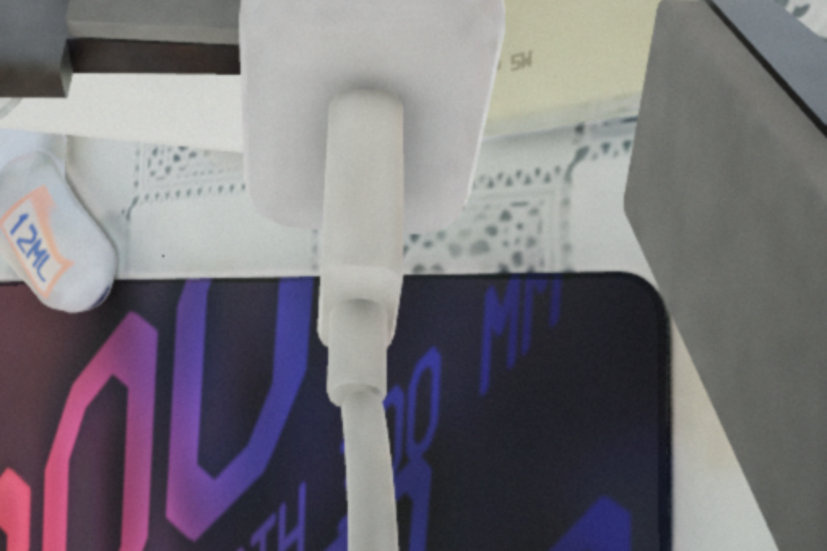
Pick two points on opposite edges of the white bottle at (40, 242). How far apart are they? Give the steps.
Real span ≈ 4.1 cm
Endpoints: (8, 264), (86, 211)
Span in the image = √((86 - 8)² + (264 - 211)²) = 94 px
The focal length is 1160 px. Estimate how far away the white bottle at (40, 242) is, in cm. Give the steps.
Distance from the camera = focal length · real span / span in the image = 1160 · 4.1 / 94 = 50.6 cm
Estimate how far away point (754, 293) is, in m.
0.06
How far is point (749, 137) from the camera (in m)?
0.07
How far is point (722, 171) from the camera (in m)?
0.07
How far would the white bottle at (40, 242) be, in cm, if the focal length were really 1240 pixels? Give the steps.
Distance from the camera = focal length · real span / span in the image = 1240 · 4.1 / 94 = 54.1 cm
